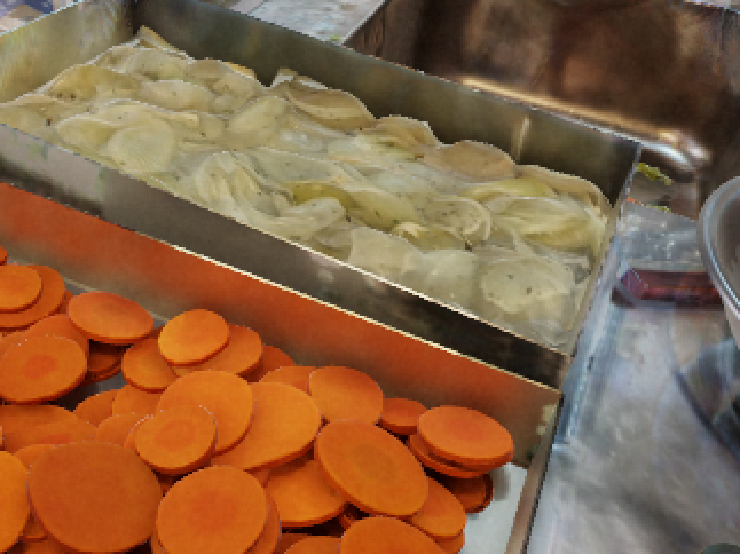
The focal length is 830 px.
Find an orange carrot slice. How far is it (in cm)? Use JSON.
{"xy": [209, 527], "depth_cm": 26.7}
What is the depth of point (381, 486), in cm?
28.6
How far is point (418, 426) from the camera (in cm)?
31.7
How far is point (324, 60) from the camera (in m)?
0.55
